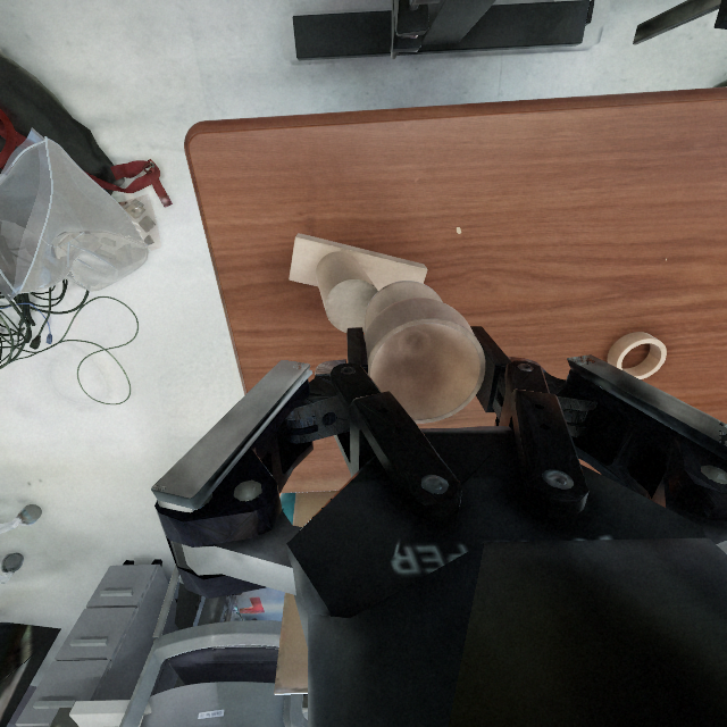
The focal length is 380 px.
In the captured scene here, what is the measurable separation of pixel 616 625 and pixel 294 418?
0.309 ft

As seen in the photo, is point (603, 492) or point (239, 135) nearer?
point (603, 492)

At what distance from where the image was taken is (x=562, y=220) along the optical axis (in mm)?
284

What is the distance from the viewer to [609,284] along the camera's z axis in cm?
30.8

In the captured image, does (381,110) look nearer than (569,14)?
Yes

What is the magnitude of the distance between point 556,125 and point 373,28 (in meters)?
0.749

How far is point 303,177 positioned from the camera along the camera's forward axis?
268mm

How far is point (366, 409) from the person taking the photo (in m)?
0.099

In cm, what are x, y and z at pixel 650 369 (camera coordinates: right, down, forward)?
(24.9, 0.5, 33.2)

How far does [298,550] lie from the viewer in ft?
0.238

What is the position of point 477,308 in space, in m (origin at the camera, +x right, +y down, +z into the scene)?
(0.095, -0.046, 0.317)

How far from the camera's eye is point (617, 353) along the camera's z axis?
326 mm

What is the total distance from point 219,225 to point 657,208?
12.71 inches

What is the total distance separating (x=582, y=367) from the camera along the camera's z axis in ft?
0.397

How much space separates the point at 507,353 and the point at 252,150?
256 mm

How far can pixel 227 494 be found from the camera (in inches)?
3.11

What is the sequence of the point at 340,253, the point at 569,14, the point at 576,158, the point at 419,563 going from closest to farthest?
the point at 419,563, the point at 340,253, the point at 576,158, the point at 569,14
